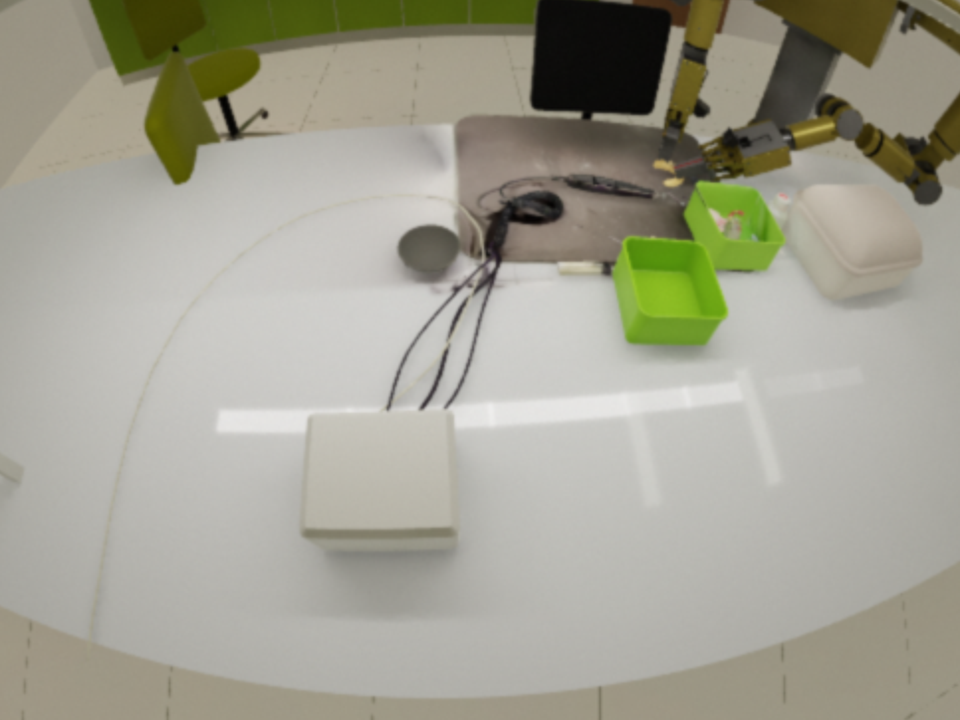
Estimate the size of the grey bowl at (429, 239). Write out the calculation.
Physical span ≈ 9.0 cm
Edge pixels: (396, 248), (459, 248)
Span in pixels = 459 − 396 = 63 px
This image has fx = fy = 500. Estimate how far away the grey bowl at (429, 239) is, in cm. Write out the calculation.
Distance from the camera = focal length × physical span ÷ span in pixels = 500 × 9.0 ÷ 63 = 71.4 cm
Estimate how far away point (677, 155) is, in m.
0.858
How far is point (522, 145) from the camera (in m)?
0.870
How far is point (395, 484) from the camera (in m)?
0.442
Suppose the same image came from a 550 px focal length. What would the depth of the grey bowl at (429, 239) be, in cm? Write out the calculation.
Distance from the camera = focal length × physical span ÷ span in pixels = 550 × 9.0 ÷ 63 = 78.6 cm
